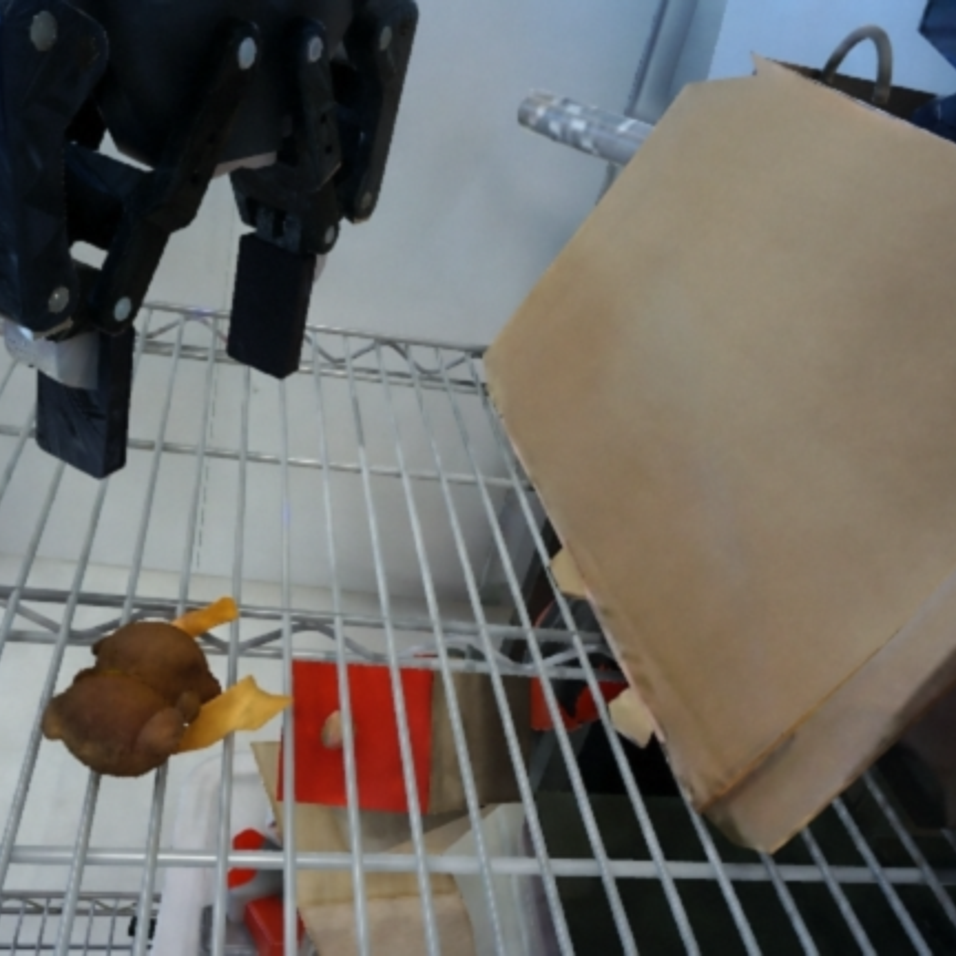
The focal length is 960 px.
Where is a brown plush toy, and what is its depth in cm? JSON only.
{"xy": [153, 707], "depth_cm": 29.0}
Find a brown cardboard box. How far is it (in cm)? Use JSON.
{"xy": [915, 368], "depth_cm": 32.8}
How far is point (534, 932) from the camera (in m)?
0.755
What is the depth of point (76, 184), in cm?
19.7
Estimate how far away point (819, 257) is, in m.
0.390
